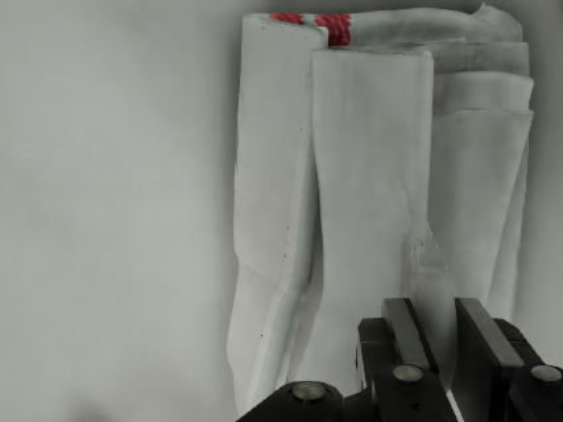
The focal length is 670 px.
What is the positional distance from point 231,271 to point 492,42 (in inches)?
4.68

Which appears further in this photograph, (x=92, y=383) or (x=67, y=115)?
(x=92, y=383)

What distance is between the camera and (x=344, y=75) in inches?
7.00

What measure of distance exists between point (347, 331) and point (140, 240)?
8.8cm

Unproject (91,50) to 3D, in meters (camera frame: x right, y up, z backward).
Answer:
(-0.063, 0.053, -0.224)

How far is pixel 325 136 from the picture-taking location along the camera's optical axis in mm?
187

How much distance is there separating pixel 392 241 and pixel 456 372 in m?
0.038

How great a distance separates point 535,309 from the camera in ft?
0.820

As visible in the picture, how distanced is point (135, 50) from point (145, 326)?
0.327 ft

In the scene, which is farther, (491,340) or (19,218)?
(19,218)

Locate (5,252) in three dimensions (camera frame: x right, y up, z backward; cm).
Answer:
(-9.9, -1.5, -24.2)

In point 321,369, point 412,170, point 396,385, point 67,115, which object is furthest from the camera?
point 67,115

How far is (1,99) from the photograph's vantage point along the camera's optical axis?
0.228m

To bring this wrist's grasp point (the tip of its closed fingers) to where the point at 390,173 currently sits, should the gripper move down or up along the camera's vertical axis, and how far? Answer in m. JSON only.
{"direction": "up", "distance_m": 0.041}

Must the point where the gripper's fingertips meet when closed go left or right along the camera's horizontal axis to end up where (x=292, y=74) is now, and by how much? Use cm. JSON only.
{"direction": "left", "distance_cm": 3.3}

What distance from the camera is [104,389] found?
25.7cm

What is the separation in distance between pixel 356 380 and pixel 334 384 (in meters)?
0.042

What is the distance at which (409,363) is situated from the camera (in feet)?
0.424

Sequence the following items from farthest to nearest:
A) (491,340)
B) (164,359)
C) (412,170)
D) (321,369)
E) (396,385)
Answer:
(164,359) → (321,369) → (412,170) → (491,340) → (396,385)

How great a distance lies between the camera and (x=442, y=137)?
8.63 inches

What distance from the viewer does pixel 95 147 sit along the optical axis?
9.14 inches

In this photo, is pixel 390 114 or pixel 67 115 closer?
pixel 390 114

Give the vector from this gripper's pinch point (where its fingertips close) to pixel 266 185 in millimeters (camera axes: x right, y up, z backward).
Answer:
(-41, 39, -43)

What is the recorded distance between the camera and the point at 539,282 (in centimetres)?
24.7

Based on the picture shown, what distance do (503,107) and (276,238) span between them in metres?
0.086

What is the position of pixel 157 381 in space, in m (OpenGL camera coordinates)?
(-0.047, -0.065, -0.256)

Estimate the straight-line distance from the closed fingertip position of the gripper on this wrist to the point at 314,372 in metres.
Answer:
0.046
